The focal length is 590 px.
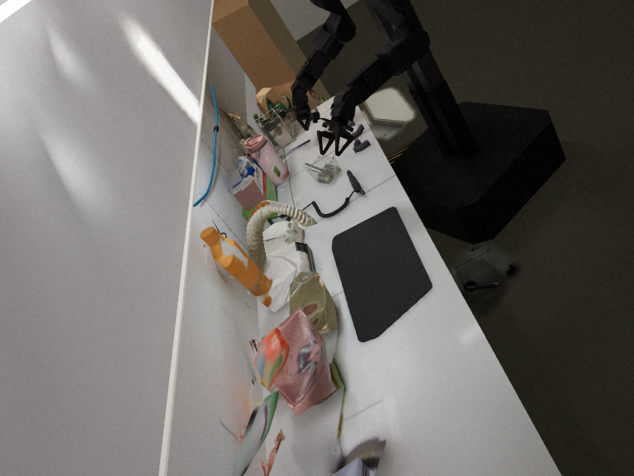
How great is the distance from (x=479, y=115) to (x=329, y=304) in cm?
142.5

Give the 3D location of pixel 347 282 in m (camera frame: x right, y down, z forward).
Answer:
(0.097, 0.139, 1.860)

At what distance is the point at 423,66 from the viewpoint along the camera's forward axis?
90.35 inches

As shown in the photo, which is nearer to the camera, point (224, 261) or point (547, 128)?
point (224, 261)

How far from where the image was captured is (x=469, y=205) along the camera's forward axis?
231.9cm

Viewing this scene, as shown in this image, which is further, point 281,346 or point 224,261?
point 224,261

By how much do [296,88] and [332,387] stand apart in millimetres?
1437

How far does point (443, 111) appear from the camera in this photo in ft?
7.88

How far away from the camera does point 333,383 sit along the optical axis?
154.3 cm

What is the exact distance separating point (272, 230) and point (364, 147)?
0.54 m

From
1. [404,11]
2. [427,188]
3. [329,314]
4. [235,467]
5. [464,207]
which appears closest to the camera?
[235,467]

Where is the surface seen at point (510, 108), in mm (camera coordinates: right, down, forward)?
(850, -567, 2618)

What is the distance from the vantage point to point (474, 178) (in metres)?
2.41

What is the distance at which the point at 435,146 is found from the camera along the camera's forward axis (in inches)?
107.10

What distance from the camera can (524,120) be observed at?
2.51 metres

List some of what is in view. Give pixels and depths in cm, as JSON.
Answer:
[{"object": "black work mat", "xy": [373, 297], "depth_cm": 174.8}, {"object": "orange bottle", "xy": [247, 268], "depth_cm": 185.3}, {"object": "white dust collector", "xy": [291, 264], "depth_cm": 194.5}, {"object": "pink tumbler", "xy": [273, 163], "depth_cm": 252.0}, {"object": "clear container", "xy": [324, 164], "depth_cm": 242.2}]

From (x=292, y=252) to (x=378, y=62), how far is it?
2.250 ft

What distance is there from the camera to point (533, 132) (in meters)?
2.42
